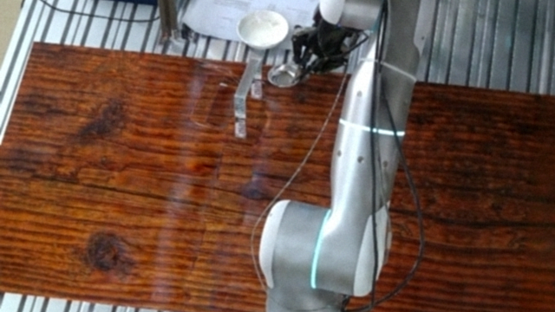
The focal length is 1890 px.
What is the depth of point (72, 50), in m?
3.723
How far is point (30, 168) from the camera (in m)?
3.524
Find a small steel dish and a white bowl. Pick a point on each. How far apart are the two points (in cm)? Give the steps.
Small steel dish: pixel (286, 73), depth: about 363.8 cm
White bowl: pixel (254, 32), depth: about 375.4 cm
Gap in the image plane: about 10.6 cm
Depth gap = 375.4 - 363.8 = 11.6 cm
Distance = sqrt(gap in the image plane^2 + depth gap^2) = sqrt(10.6^2 + 11.6^2) = 15.7 cm
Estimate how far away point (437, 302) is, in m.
3.342
